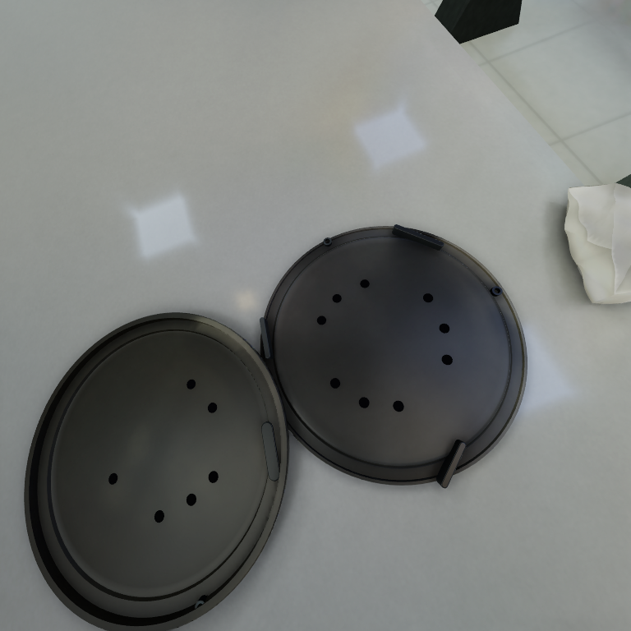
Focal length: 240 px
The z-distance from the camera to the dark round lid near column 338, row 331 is 0.19 meters.
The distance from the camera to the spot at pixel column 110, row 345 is 0.21 meters.
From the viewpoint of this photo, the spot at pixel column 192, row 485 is 0.18 meters away.
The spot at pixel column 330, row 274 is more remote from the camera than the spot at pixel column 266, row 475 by 0.04 meters.
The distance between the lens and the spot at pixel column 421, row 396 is 0.17 meters.
